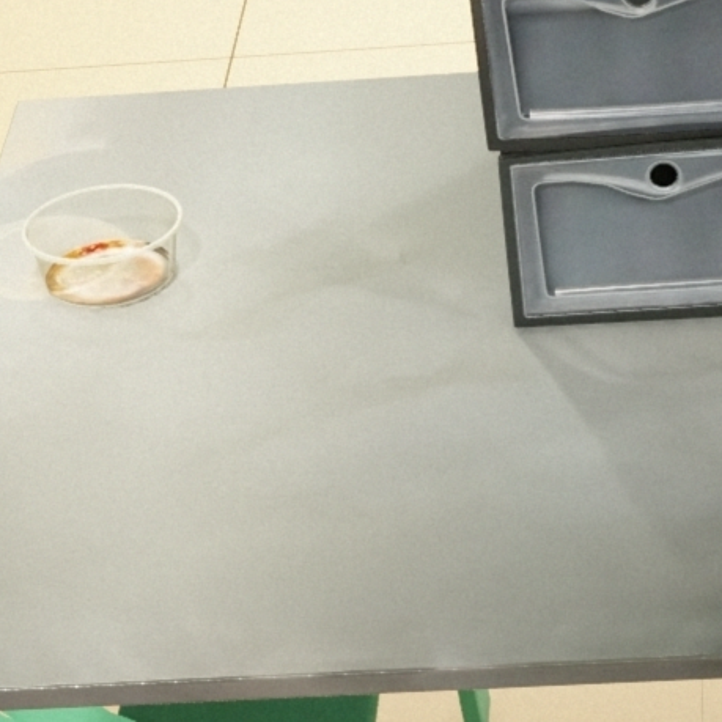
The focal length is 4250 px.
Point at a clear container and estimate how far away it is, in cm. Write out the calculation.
Location: (84, 260)
Edges: (34, 255), (176, 237)
Apparent size = sqrt((176 - 34)**2 + (255 - 237)**2) = 143 px
True size ~ 10.8 cm
Depth = focal length * true size / apparent size = 4250 * 10.8 / 143 = 321.0 cm
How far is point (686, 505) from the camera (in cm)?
286.3
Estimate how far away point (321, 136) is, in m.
3.416
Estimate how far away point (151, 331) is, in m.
3.156
